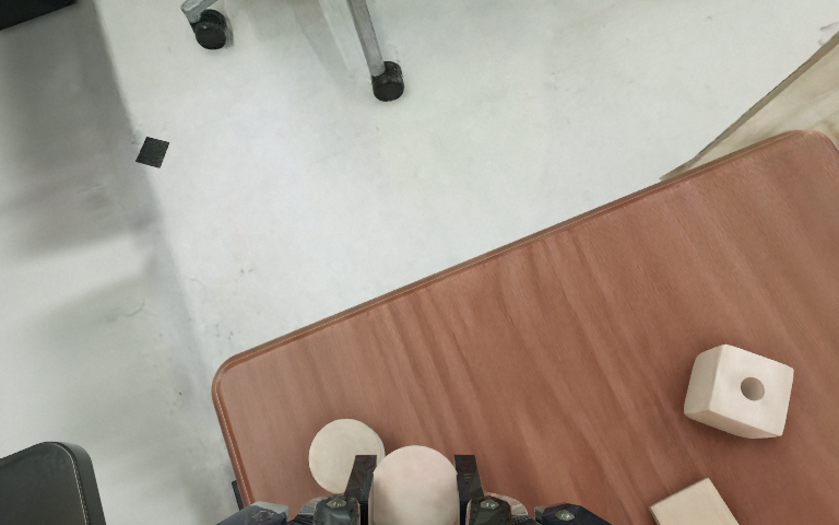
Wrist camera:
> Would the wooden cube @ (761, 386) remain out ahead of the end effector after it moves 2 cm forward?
yep
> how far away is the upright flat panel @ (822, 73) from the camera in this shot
32.4 cm
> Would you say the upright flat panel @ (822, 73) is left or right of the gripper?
right
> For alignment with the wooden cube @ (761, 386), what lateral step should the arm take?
14.4 cm to the right
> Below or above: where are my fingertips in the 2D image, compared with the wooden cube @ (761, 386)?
below
